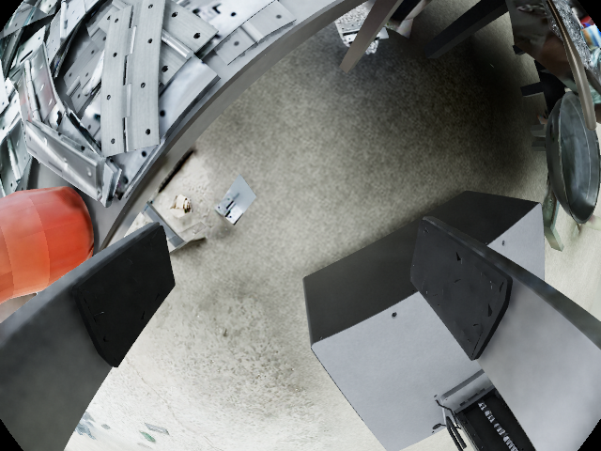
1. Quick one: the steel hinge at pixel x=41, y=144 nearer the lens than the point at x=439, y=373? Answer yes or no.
yes
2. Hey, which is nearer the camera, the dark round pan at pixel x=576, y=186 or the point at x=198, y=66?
the point at x=198, y=66
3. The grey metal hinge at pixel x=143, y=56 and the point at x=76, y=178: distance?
108mm
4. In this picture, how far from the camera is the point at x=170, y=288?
78mm
